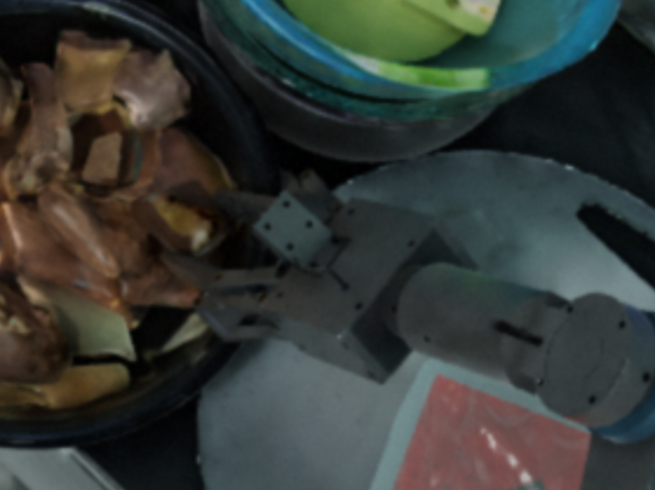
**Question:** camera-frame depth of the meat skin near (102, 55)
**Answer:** about 109.3 cm

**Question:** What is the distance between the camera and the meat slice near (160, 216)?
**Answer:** about 104.5 cm

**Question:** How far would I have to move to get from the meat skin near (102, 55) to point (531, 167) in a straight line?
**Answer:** about 29.2 cm

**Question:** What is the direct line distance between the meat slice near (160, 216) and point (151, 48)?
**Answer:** about 12.4 cm

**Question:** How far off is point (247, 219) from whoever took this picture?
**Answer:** about 105.0 cm

